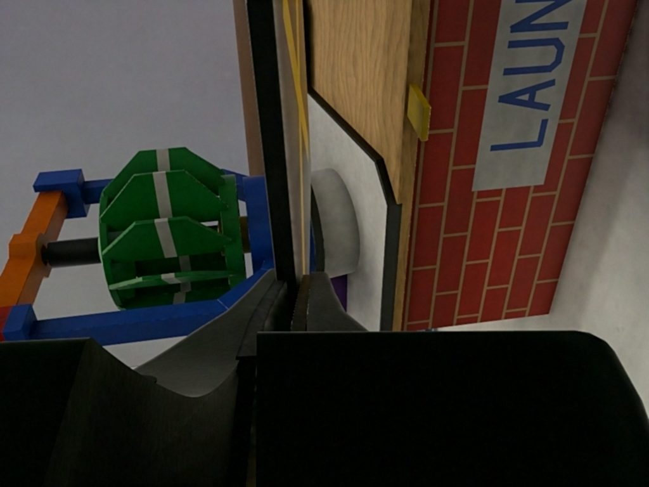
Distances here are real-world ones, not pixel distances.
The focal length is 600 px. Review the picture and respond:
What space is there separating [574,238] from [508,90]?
0.101 metres

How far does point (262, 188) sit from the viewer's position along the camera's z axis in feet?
1.033

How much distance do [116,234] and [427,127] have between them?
0.583 ft

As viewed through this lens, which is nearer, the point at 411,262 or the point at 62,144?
the point at 411,262

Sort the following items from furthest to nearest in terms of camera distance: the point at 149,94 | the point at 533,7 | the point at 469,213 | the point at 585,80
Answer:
the point at 149,94
the point at 469,213
the point at 585,80
the point at 533,7

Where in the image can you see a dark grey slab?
[284,149]

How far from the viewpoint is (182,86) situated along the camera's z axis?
2.343 feet

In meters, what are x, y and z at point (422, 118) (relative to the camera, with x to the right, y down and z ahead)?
(0.037, -0.047, 0.225)

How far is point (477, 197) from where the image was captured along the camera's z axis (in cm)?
30.1

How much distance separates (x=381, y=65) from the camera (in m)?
0.259

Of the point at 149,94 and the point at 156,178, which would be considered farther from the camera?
the point at 149,94

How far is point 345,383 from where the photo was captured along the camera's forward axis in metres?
0.034

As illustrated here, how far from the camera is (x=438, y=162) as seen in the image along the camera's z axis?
28.5cm

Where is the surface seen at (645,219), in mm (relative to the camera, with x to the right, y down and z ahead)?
(143, -11, 265)

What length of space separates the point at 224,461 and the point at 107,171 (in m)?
0.753

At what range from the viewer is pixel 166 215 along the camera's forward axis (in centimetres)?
30.0

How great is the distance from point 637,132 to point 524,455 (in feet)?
0.897

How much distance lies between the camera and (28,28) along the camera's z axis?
25.38 inches
